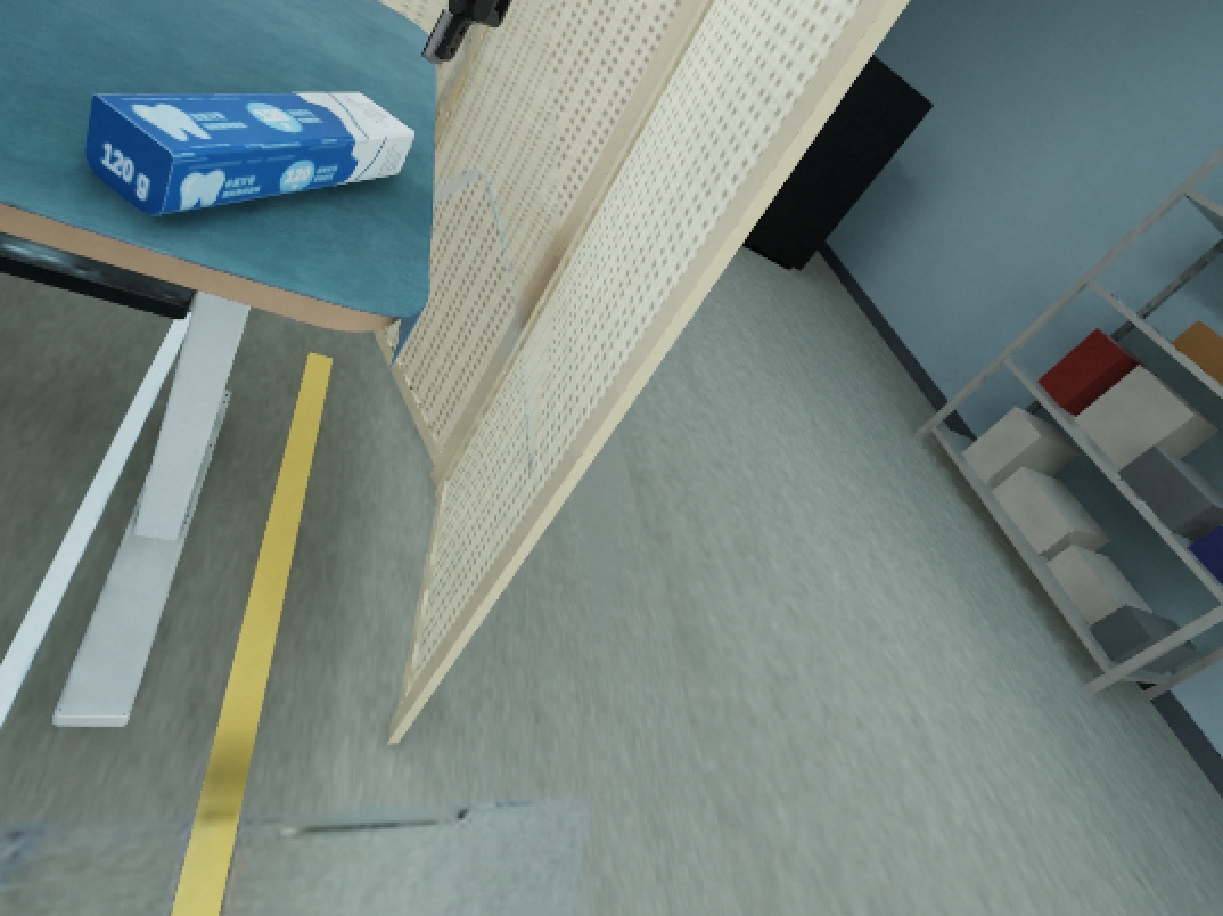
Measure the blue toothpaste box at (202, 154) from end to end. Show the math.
Actual span ~ 22.1 cm
Opposite edges: (86, 154), (404, 154)
Apparent span = 404 - 86 = 318 px
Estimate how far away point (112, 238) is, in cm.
38.0
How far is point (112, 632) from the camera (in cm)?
85.3
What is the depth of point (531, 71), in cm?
115.4
